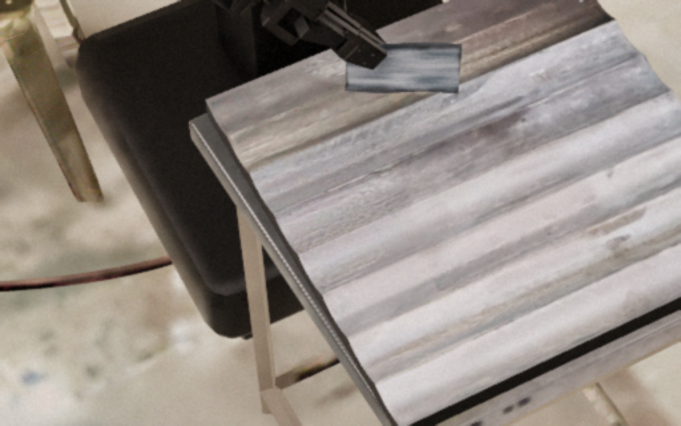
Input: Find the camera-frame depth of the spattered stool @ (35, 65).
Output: 2.65 meters
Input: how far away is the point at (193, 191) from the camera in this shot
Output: 2.61 meters
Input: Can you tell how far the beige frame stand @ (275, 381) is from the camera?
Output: 2.59 meters
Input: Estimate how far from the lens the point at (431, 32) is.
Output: 2.11 meters
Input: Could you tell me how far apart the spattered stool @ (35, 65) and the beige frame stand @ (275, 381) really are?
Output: 0.59 meters
